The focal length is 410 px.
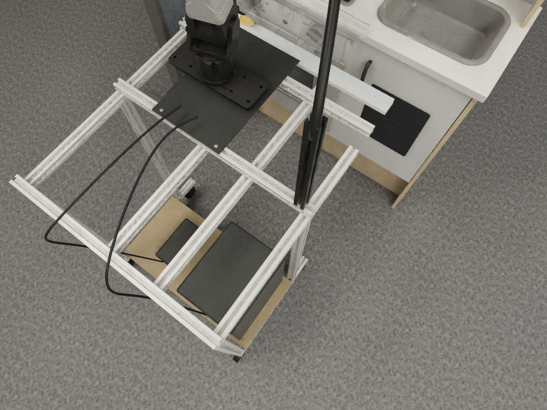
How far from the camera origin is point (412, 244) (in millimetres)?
1338

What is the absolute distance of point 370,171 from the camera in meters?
1.38

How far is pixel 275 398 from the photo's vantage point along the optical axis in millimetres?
1181

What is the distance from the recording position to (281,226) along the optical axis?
4.453ft

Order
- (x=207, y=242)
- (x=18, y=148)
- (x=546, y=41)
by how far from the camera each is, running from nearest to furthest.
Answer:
(x=207, y=242) < (x=18, y=148) < (x=546, y=41)

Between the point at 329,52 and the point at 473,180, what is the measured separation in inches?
46.33

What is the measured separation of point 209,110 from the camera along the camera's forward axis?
0.76m

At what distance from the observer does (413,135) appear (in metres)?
1.01

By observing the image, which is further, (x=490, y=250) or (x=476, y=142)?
(x=476, y=142)

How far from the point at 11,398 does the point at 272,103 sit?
1179 millimetres

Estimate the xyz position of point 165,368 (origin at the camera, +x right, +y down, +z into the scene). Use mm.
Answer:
(-311, 466, 1206)

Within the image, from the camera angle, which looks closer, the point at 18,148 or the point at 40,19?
the point at 18,148

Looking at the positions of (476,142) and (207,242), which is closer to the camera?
(207,242)

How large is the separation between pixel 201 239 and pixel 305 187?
0.21m

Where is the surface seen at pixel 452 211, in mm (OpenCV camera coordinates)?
(589, 20, 1377)

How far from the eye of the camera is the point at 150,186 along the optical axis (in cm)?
140.5

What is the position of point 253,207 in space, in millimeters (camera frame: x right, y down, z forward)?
(-67, 5, 1381)

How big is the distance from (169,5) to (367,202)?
847 mm

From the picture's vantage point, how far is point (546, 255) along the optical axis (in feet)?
4.35

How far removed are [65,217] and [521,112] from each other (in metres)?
1.55

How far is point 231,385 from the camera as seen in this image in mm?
1192

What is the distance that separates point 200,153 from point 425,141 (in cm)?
56.4

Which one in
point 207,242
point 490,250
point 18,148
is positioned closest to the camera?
point 207,242
